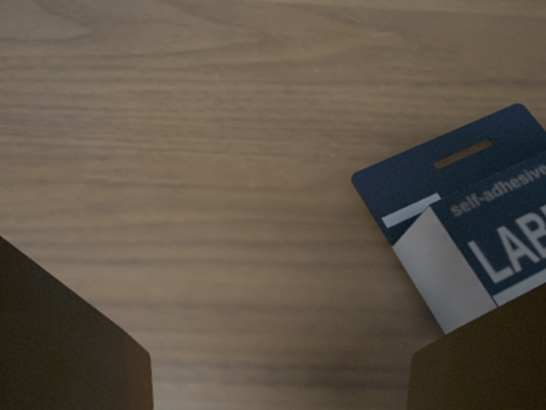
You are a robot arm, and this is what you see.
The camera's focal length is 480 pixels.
Which object has the greater depth, the surface at <376, 277> or the surface at <526, 76>?
[A] the surface at <376, 277>
[B] the surface at <526, 76>
-> [B] the surface at <526, 76>
Of the surface at <293, 6> and the surface at <427, 180>, which has the smaller depth?
[A] the surface at <427, 180>
[B] the surface at <293, 6>
-> [A] the surface at <427, 180>
Quick one: depth of the surface at <483, 112>?
[A] 7.5 inches
[B] 20.9 inches
[C] 12.5 inches
[D] 4.5 inches
-> [A] 7.5 inches
What's the distance from my viewpoint to the surface at <183, 146>?
[A] 3.8 inches
[B] 7.0 inches
[C] 12.8 inches
-> [B] 7.0 inches
